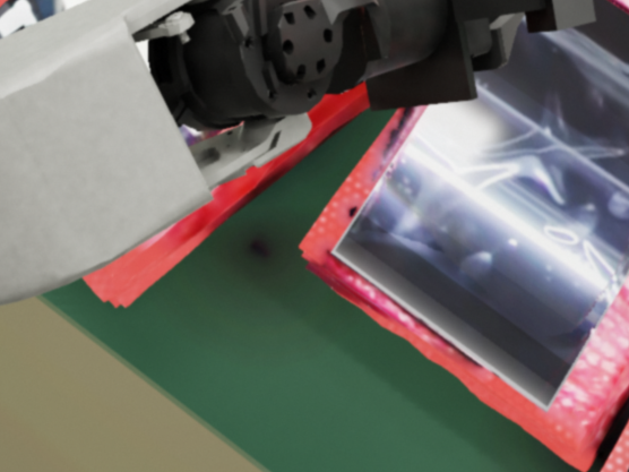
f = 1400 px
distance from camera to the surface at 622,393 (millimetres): 872
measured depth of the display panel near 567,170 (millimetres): 853
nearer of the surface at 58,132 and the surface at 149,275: surface at 58,132
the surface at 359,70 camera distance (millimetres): 659
